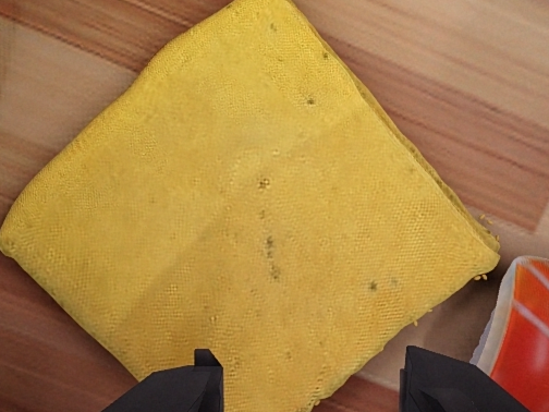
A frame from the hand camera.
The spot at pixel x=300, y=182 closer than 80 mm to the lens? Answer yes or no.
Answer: No
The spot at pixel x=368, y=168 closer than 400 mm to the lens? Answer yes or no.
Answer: Yes
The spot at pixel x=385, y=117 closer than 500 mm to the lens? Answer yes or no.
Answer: Yes
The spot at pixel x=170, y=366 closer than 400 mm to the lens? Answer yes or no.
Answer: Yes
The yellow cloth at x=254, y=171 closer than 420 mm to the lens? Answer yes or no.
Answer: Yes
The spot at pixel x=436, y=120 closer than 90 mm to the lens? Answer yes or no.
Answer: No
